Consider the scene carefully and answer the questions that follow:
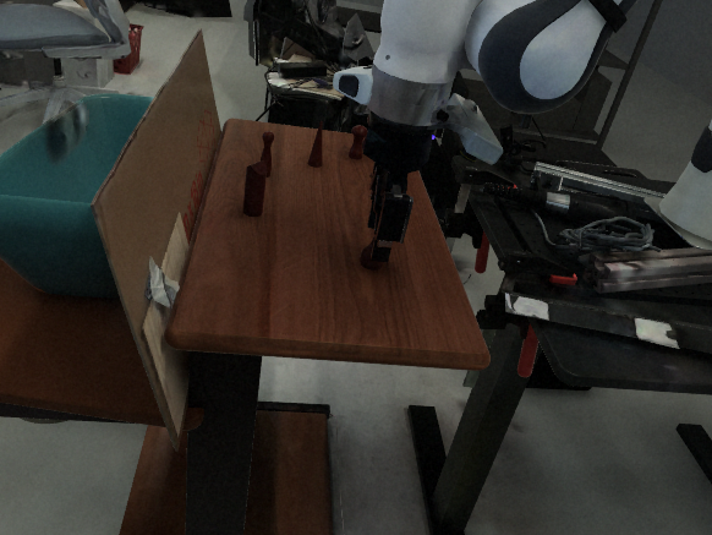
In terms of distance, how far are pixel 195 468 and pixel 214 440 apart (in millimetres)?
59

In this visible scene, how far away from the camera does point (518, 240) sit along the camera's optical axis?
3.002 feet

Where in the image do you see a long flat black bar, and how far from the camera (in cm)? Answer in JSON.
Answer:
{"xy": [641, 326], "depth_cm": 74.4}

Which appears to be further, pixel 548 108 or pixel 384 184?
pixel 384 184

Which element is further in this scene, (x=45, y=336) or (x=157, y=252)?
(x=45, y=336)

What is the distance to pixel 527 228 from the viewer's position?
0.929 metres

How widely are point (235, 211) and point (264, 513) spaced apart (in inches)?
27.79

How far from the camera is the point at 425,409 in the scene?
5.127 ft

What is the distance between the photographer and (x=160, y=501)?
1217 mm

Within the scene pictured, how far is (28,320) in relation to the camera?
778 mm

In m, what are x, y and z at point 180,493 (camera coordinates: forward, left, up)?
(1.237, 0.354, -0.456)

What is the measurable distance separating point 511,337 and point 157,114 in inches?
25.98

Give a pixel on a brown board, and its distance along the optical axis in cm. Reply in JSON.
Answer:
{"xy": [148, 209], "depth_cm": 62.5}

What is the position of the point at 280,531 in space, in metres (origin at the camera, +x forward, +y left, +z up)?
(1.207, 0.147, -0.517)

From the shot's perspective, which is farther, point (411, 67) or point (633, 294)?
point (633, 294)

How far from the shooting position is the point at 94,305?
82.2cm

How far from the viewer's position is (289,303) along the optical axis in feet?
2.208

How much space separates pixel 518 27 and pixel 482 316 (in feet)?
1.450

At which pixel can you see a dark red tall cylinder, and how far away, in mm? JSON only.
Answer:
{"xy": [253, 176], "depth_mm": 776}

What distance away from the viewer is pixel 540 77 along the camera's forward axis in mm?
511
